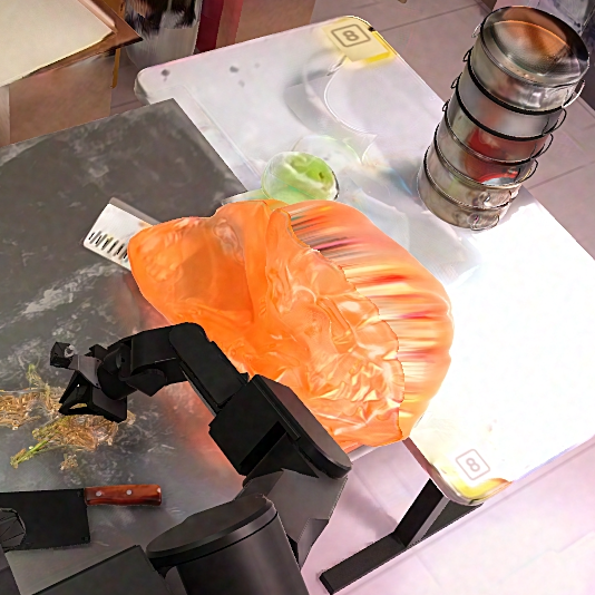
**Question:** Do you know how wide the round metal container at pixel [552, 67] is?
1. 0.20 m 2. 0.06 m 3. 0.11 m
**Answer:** 1

